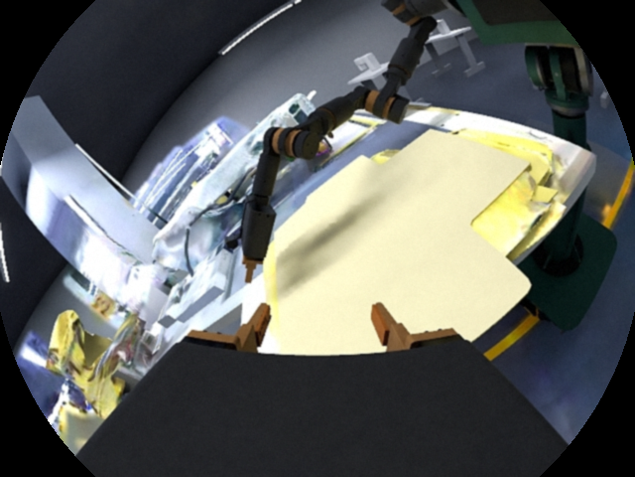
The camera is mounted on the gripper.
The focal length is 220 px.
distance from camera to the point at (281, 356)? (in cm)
7.6 centimetres

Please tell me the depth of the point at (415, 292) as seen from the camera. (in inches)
10.4 inches

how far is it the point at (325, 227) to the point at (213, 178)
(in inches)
21.8 inches

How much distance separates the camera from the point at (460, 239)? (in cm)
26.3 centimetres

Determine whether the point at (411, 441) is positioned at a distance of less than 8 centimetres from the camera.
yes

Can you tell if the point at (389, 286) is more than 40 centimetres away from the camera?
no

